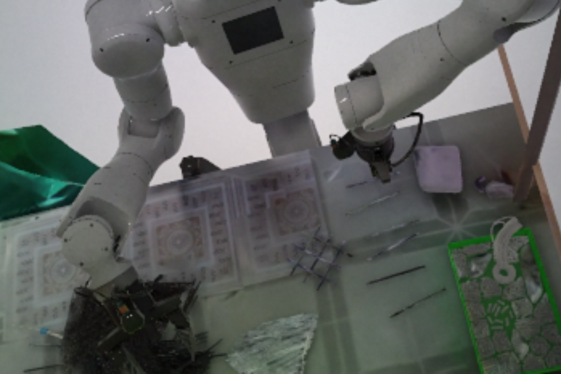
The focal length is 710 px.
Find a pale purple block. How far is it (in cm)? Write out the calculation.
Position in the image: (429, 164)
Opposite edges: (416, 169), (460, 169)
Span in the image = 460 − 416 = 44 px
Physical span ≈ 8.8 cm
Depth = focal length × physical span ÷ span in the image = 710 × 8.8 ÷ 44 = 142.0 cm
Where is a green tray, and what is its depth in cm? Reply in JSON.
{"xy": [548, 291], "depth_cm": 125.6}
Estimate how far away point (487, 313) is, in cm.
127.3
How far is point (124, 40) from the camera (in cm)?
109.0
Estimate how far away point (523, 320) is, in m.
1.252
